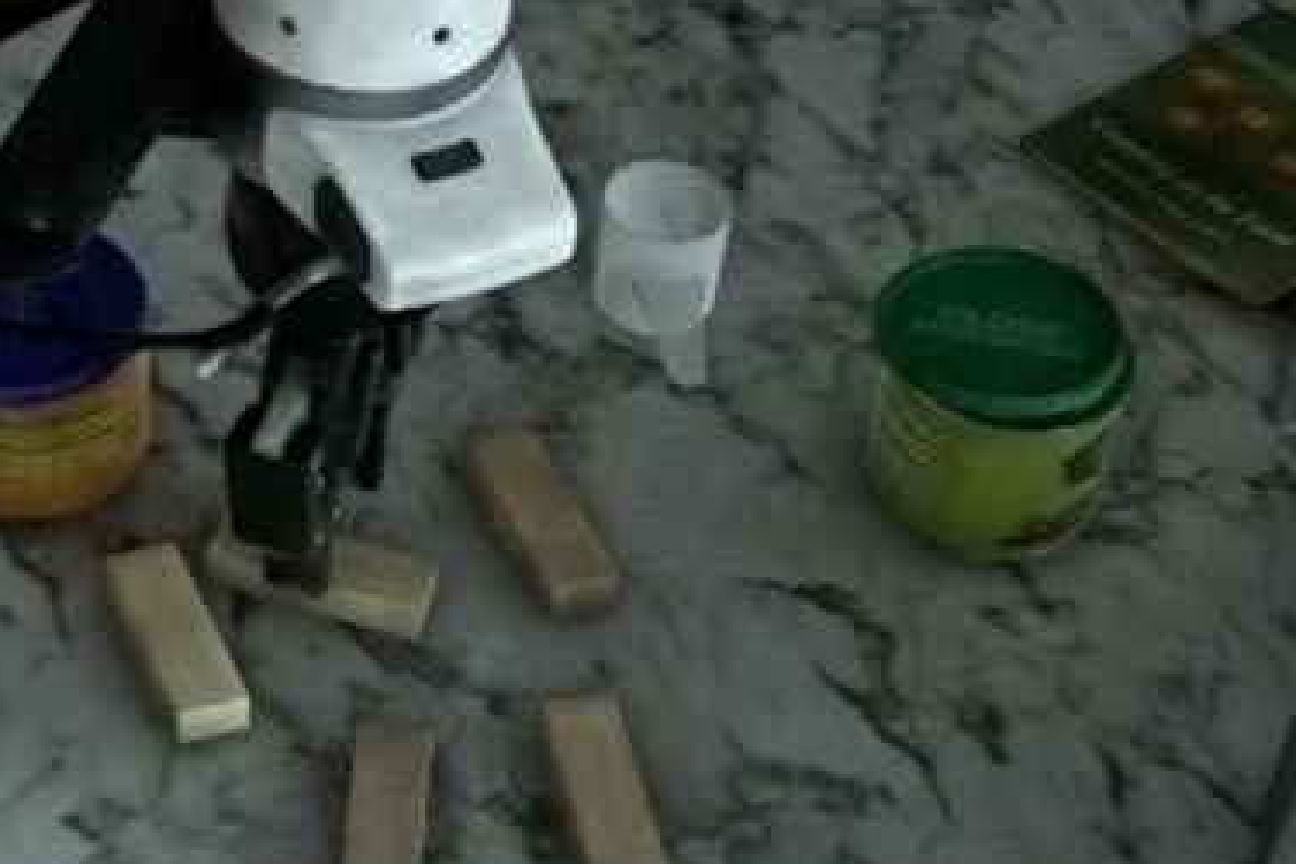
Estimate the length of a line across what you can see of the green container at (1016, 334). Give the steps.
Real span ≈ 8.5 cm
Edge pixels: (874, 310), (1122, 352)
Span in the image = sqrt((1122 - 874)^2 + (352 - 310)^2) = 252 px
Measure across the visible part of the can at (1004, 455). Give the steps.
Real span ≈ 9.0 cm
Edge pixels: (861, 470), (1112, 445)
Span in the image = sqrt((1112 - 861)^2 + (470 - 445)^2) = 252 px
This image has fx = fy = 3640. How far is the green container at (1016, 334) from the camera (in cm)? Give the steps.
Distance from the camera = focal length * real span / span in the image = 3640 * 8.5 / 252 = 122.8 cm
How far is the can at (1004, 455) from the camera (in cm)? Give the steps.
Distance from the camera = focal length * real span / span in the image = 3640 * 9.0 / 252 = 130.0 cm
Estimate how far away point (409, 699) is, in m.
1.21
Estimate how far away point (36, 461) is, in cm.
122.9
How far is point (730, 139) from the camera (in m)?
1.42
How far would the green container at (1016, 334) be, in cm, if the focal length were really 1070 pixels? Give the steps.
Distance from the camera = focal length * real span / span in the image = 1070 * 8.5 / 252 = 36.1 cm
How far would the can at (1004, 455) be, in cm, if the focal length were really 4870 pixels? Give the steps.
Distance from the camera = focal length * real span / span in the image = 4870 * 9.0 / 252 = 173.9 cm
